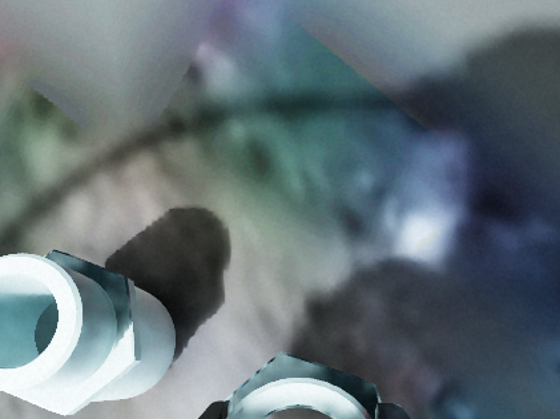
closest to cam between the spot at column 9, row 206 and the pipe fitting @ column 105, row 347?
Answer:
the pipe fitting @ column 105, row 347
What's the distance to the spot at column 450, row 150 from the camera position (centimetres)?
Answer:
approx. 17.8 cm
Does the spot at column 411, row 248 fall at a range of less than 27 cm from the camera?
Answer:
yes
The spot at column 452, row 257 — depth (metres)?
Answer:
approx. 0.168 m
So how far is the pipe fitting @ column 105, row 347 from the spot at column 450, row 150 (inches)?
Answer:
approx. 4.5 in
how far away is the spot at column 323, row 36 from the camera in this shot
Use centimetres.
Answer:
approx. 19.1 cm
